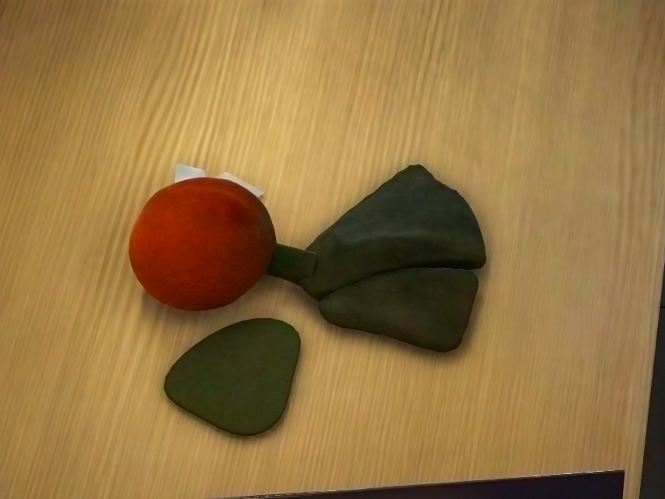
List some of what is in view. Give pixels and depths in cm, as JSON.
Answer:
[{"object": "plush toy", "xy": [209, 242], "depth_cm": 123.2}]

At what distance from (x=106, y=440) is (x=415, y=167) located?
0.234m

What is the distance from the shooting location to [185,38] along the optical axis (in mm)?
1404

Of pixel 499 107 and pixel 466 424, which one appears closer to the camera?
pixel 466 424

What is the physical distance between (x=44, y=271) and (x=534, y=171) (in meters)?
0.275

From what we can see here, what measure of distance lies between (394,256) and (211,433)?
0.134 meters

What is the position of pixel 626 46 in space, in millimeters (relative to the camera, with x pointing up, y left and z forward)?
(117, -169, 1383)

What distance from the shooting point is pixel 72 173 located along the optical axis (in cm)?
134.4

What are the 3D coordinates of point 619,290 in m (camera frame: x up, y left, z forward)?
(-0.022, -0.152, 1.276)

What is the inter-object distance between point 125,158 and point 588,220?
0.261 m

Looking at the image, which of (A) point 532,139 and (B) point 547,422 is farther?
(A) point 532,139

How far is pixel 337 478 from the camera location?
1212 millimetres

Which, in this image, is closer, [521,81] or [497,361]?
[497,361]

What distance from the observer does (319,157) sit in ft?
4.405

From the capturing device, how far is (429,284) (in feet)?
4.128

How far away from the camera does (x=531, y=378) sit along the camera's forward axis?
4.081 feet

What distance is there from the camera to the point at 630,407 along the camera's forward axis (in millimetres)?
1230

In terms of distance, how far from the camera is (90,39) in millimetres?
1407
